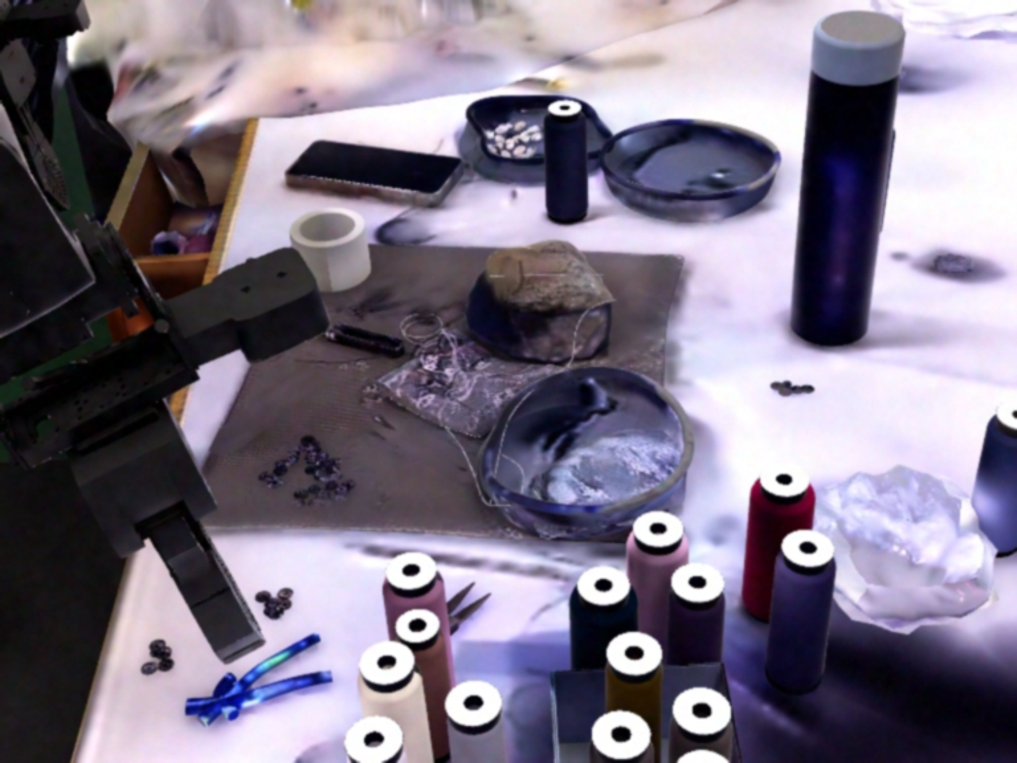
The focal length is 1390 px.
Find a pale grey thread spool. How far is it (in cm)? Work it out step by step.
Location: (470, 704)
Edge pixels: (447, 725), (503, 720)
Apparent size = √((503 - 447)² + (725 - 720)²) = 56 px
Actual size ≈ 2.8 cm
Depth = focal length × actual size / apparent size = 1390 × 2.8 / 56 = 69.5 cm
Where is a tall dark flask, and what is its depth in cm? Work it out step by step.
Location: (844, 251)
Edge pixels: (798, 203), (883, 210)
Apparent size = √((883 - 798)² + (210 - 203)²) = 85 px
Actual size ≈ 6.1 cm
Depth = focal length × actual size / apparent size = 1390 × 6.1 / 85 = 99.8 cm
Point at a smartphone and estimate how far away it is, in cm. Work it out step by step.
Location: (317, 167)
Edge pixels: (292, 162), (455, 184)
Apparent size = √((455 - 292)² + (184 - 162)²) = 164 px
Actual size ≈ 16.3 cm
Depth = focal length × actual size / apparent size = 1390 × 16.3 / 164 = 138.2 cm
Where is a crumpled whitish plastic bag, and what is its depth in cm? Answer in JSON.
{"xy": [899, 522], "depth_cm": 87.3}
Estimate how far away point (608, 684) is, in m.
0.715
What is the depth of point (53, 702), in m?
1.395
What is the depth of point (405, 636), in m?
0.732
